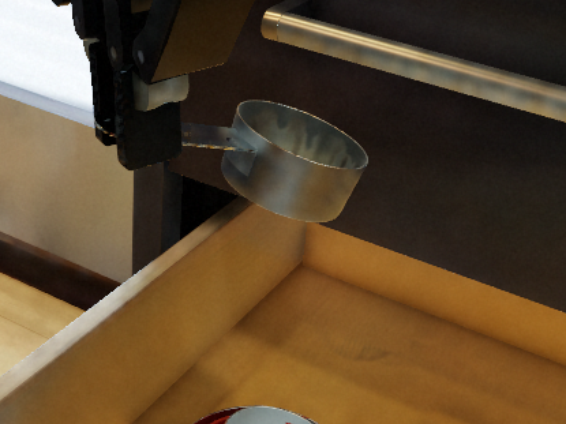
Prompt: Say the depth of the measuring cup located at <274, 138>. I need it in millimeters. Answer in JSON.
Response: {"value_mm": 403}

Prompt: How far away from the viewer does the spot at <381, 236> sit? I need it in millimeters. Answer in JSON.
Response: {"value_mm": 493}

Prompt: Depth to the spot at <284, 127>, please. I need it in millimeters. Answer in JSON.
Response: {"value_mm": 402}

Prompt: is the spot at <348, 296> nearer to camera compared to the spot at <210, 391>
Answer in JSON.
Response: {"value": false}

Prompt: Hey, which is nearer the camera, the spot at <547, 314> or the spot at <33, 325>? Answer in JSON.
Response: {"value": "spot at <547, 314>"}

Prompt: The measuring cup located at <274, 138> from the spot at <348, 296>, distance? I need it in millimeters. Answer in JSON.
Response: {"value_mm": 278}

Prompt: Depth of the spot at <438, 379> from the viewer? I need it in millimeters. Answer in JSON.
Response: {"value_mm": 592}

